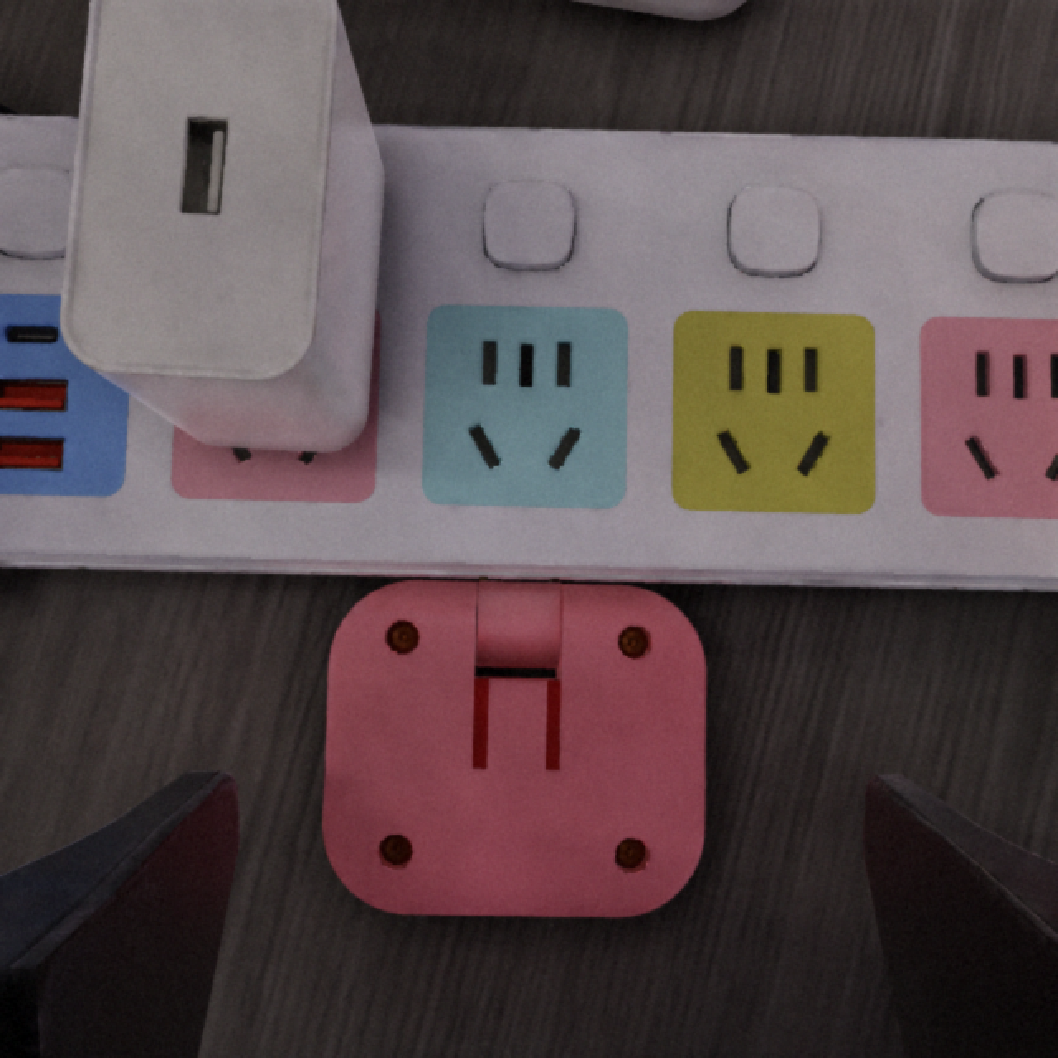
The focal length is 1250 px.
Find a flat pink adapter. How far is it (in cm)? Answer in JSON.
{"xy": [420, 827], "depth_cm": 21.0}
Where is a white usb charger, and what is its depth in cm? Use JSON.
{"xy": [169, 179], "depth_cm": 15.6}
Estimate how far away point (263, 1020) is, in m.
0.230
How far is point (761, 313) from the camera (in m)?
0.212
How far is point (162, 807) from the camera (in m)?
0.157
